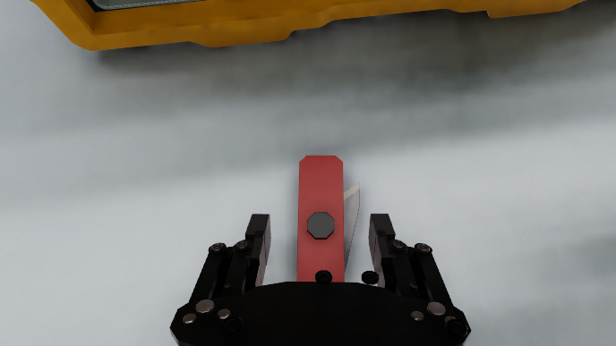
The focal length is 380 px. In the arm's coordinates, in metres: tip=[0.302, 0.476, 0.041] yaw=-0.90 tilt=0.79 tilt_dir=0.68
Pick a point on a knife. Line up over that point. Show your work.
Knife: pixel (325, 240)
Going straight down, the gripper lands at: (320, 231)
Error right in the picture: about 0.003 m
Error up in the picture: about -0.004 m
Picture right, in the arm's axes = (cos(yaw), sin(yaw)) = (cos(-0.90), sin(-0.90)) = (0.622, -0.783)
Picture up, in the arm's axes = (-sin(yaw), cos(yaw)) = (0.783, 0.622)
Move = error right * picture right + error up * picture up = 0.003 * (0.622, -0.783) + (-0.004) * (0.783, 0.622) = (-0.001, -0.005) m
Goal = tip + move = (0.302, 0.476) + (-0.001, -0.005) = (0.301, 0.471) m
Distance to move = sqrt((-0.001)^2 + (-0.005)^2) = 0.005 m
Lined up before moving (within 0.02 m)? 0.005 < 0.02, so yes
